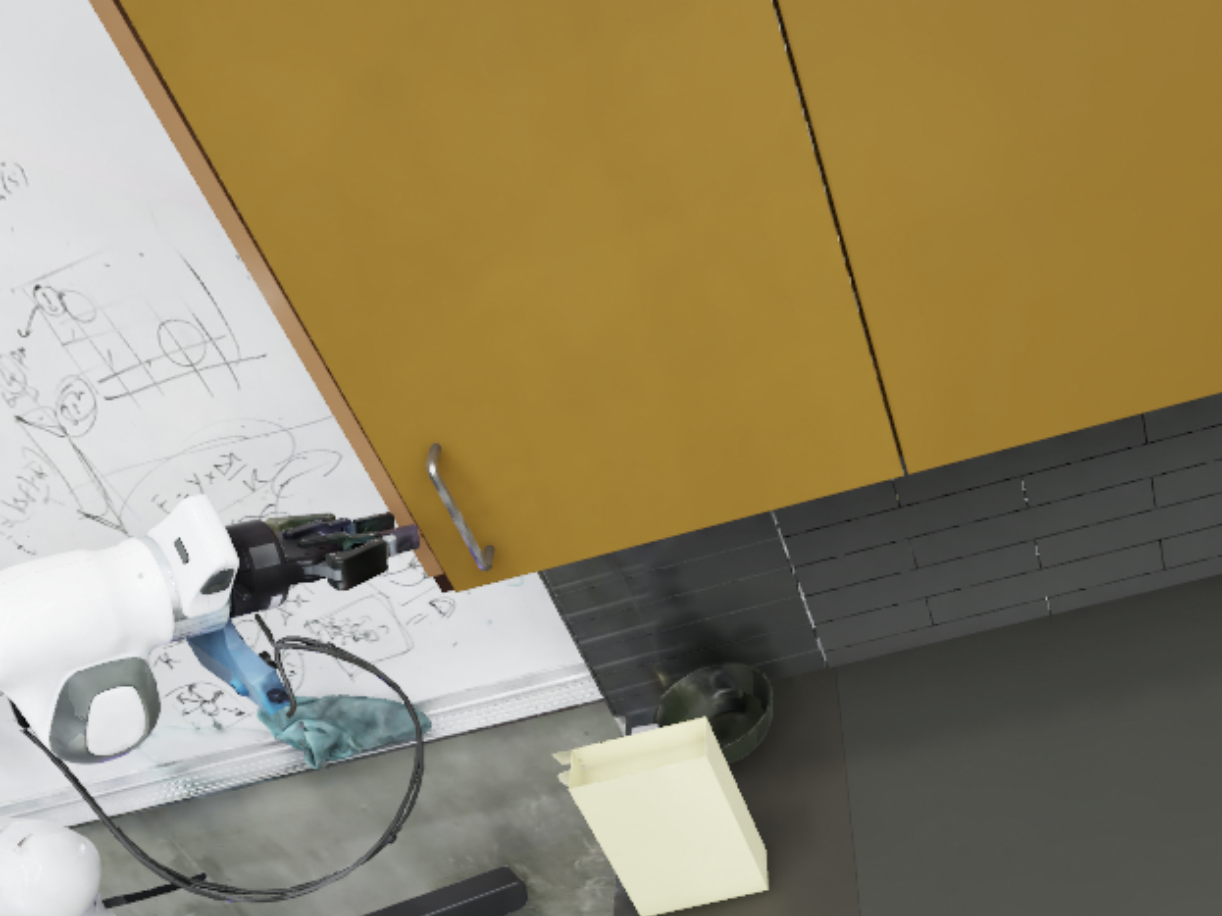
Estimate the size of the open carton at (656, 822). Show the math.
Actual span ≈ 17.1 cm
Endpoints: (596, 837), (743, 801)
Span in pixels = √((743 - 596)² + (837 - 801)²) = 151 px
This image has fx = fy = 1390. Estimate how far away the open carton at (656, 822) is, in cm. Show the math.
Distance from the camera = focal length × actual span / span in pixels = 1390 × 17.1 / 151 = 157.4 cm
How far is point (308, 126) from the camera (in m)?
1.072
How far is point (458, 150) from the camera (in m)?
1.086
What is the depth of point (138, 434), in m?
1.795
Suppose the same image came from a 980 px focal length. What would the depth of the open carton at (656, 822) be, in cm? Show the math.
Distance from the camera = focal length × actual span / span in pixels = 980 × 17.1 / 151 = 111.0 cm
